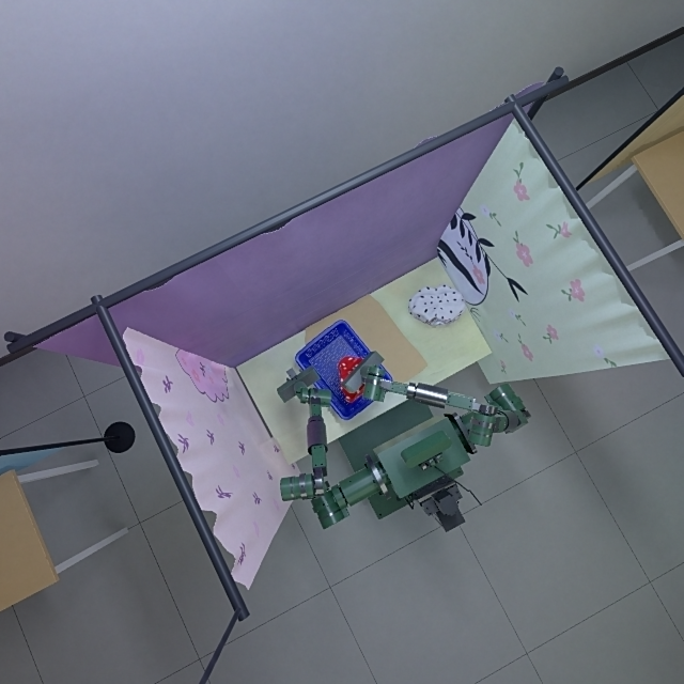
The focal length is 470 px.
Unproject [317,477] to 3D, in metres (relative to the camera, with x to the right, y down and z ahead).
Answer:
(-0.065, 0.363, 1.260)

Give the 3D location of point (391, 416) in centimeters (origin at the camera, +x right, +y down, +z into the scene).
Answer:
(26.6, 39.8, 251.1)

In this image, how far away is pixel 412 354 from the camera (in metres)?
2.05

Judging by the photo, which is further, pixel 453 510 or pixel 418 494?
pixel 418 494

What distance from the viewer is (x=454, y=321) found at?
2053 mm

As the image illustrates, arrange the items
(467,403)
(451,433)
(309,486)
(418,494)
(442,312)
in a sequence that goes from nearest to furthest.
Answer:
(309,486) < (467,403) < (451,433) < (418,494) < (442,312)

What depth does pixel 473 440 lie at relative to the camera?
1.32 metres

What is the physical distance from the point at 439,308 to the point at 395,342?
23.8 cm

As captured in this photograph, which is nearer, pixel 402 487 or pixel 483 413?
pixel 483 413

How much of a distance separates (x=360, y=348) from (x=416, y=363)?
0.864 ft

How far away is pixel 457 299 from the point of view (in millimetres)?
2002

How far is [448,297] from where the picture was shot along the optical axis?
2007 mm

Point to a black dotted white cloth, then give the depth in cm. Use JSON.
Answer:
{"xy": [437, 299], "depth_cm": 200.6}

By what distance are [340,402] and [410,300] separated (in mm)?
531

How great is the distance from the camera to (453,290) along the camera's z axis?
6.644 feet

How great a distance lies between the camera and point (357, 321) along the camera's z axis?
6.783 feet

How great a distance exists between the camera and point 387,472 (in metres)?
1.56

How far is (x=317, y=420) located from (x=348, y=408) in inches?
23.18
